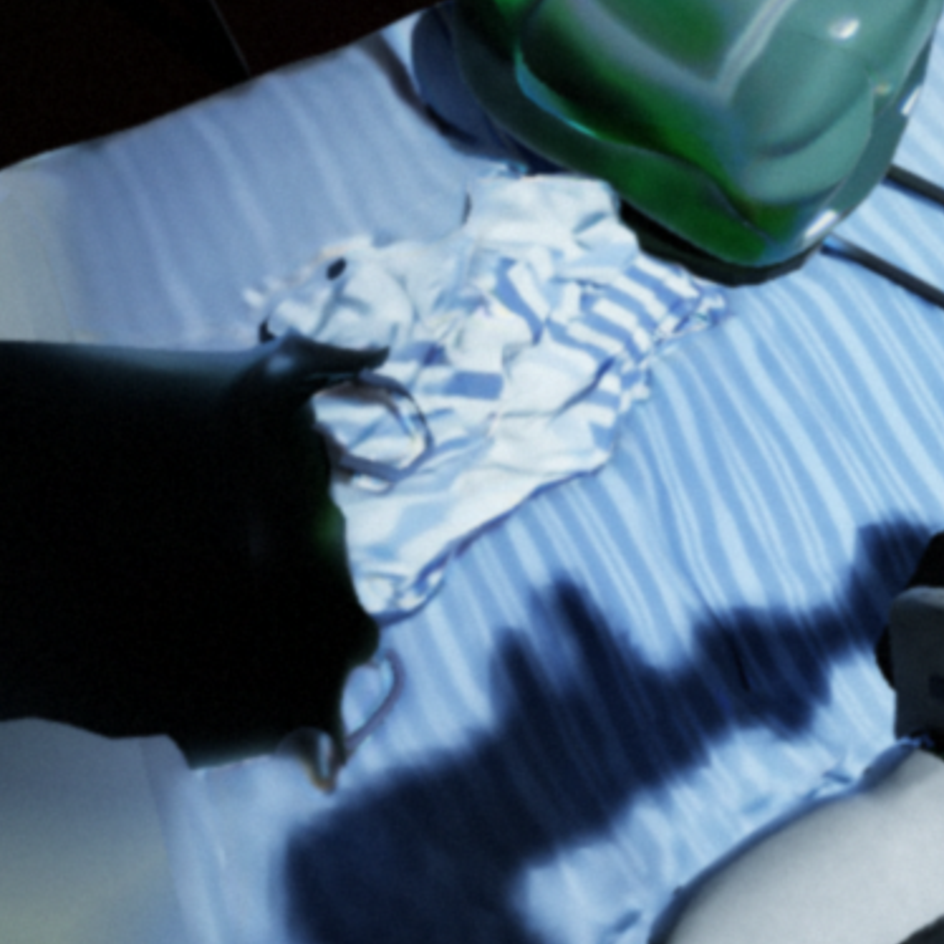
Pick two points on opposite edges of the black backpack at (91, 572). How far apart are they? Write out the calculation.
Actual span ≈ 31.8 cm
Edge pixels: (89, 343), (94, 733)
Span in the image = √((94 − 89)² + (733 − 343)²) = 390 px
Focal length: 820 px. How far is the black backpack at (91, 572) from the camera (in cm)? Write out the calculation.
Depth = focal length × actual span / span in the image = 820 × 31.8 / 390 = 66.9 cm
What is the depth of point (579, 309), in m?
0.801
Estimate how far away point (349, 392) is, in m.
0.744
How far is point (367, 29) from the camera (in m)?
1.541
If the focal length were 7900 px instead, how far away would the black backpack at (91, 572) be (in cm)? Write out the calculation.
Depth = focal length × actual span / span in the image = 7900 × 31.8 / 390 = 644.2 cm
